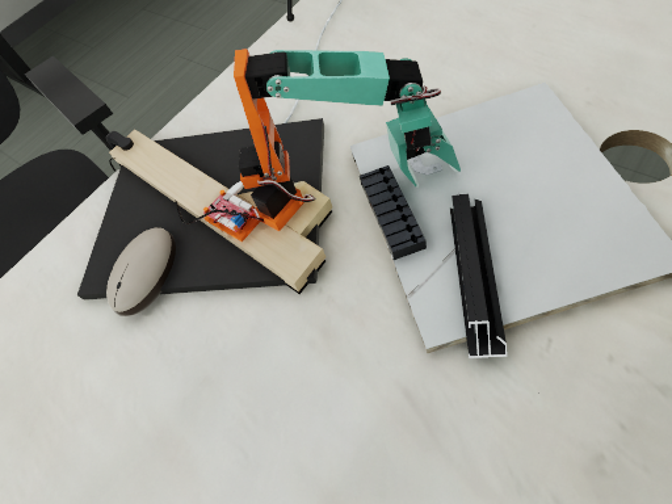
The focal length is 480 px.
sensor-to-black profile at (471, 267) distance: 46.9 centimetres
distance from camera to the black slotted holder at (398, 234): 51.6 centimetres
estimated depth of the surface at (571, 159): 54.5 centimetres
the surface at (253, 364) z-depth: 50.5 centimetres
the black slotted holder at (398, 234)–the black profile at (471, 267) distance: 8.8 centimetres
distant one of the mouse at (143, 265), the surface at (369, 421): The mouse at (143, 265)
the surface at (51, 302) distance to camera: 60.2 centimetres
